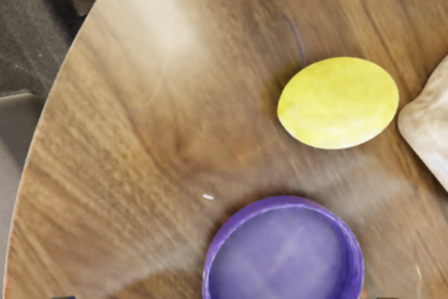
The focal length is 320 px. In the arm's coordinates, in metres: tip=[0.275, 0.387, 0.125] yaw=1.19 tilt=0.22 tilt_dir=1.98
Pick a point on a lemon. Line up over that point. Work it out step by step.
Lemon: pixel (321, 103)
Going straight down, the gripper lands at: (210, 191)
Error right in the image ~ 0.048 m
Error up in the image ~ 0.055 m
Image right, in the arm's axes = (cos(yaw), sin(yaw)) = (cos(1.19), sin(1.19)) = (0.372, 0.928)
Image up, in the arm's axes = (-sin(yaw), cos(yaw)) = (-0.928, 0.372)
Move = error right * image right + error up * image up = 0.048 * (0.372, 0.928) + 0.055 * (-0.928, 0.372) = (-0.033, 0.065) m
Target = tip + move = (0.275, 0.387) + (-0.033, 0.065) = (0.242, 0.452) m
Length of the move = sqrt((-0.033)**2 + 0.065**2) = 0.073 m
Lined up to begin with (within 0.02 m)? 0.073 >= 0.02, so no
